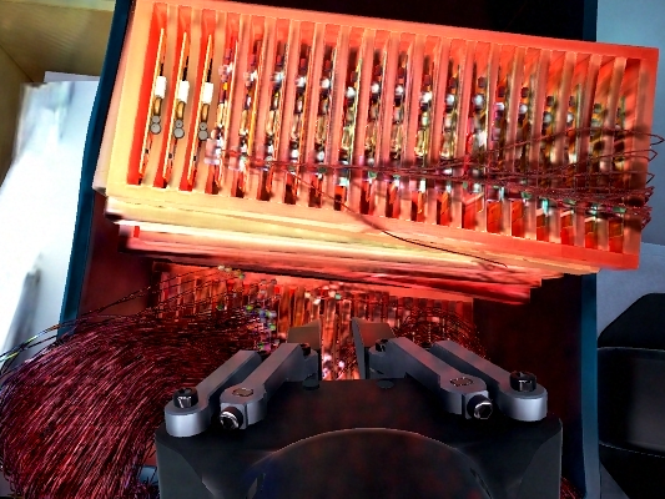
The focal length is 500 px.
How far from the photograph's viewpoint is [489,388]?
0.124 meters

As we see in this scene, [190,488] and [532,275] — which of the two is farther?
[532,275]

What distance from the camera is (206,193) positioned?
13.13 inches

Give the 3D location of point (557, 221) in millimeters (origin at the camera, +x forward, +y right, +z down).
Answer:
(358, 155, -19)

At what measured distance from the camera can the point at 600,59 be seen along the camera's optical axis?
36.1 cm

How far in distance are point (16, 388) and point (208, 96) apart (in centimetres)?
25.3

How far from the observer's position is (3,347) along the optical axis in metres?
0.624

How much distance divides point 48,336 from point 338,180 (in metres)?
0.513

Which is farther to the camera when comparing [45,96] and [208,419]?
[45,96]

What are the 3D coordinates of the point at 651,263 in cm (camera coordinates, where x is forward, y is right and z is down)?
(77.7, 47.4, 2.1)

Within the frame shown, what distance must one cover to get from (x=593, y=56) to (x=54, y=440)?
45.9 cm

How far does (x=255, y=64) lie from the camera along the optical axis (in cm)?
34.6

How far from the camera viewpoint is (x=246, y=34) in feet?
1.158

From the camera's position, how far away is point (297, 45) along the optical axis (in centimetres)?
35.2

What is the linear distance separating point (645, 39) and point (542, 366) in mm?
1112

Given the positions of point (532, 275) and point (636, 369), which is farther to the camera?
point (636, 369)

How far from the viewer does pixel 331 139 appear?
0.350 m

